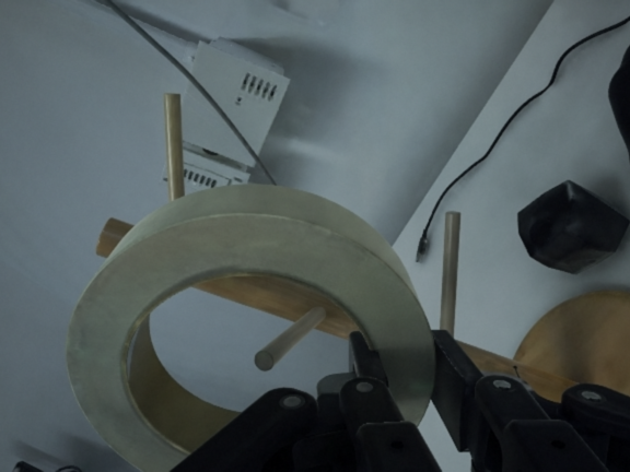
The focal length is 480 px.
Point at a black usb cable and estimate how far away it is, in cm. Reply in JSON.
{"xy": [421, 245], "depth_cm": 65.6}
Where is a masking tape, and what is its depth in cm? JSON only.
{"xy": [113, 349], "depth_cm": 14.6}
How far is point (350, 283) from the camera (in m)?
0.136
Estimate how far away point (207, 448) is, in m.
0.095
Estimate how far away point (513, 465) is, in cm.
9.3
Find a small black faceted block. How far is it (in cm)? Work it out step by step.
Pixel: (562, 216)
Opposite edges: (527, 206), (612, 253)
Size in the image = √((612 - 527)² + (253 - 206)²) = 97 px
True size ≈ 7.2 cm
Distance from the camera = focal length · true size / size in the image = 480 · 7.2 / 97 = 35.6 cm
